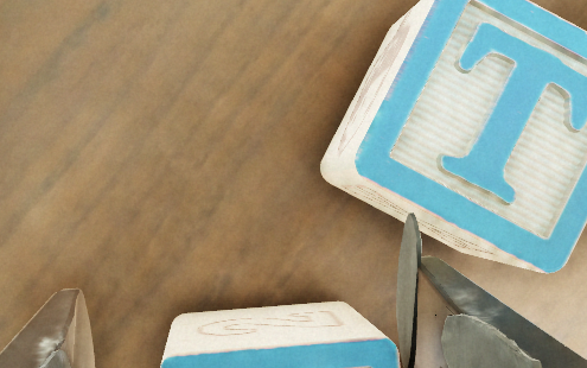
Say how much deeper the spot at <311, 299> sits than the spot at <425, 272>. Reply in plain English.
Approximately 0.033 meters.

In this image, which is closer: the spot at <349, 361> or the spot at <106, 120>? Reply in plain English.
I'd say the spot at <349, 361>.

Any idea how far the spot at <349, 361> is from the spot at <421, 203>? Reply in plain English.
Roughly 0.022 meters in a straight line.

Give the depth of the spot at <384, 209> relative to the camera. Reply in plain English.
It's about 0.120 meters away.

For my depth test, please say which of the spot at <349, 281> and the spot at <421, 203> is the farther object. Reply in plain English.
Looks like the spot at <349, 281>.

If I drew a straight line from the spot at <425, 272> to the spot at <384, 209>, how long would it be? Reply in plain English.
Around 0.030 meters, point to point.

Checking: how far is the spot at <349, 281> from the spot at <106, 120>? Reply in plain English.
Somewhere around 0.048 meters.

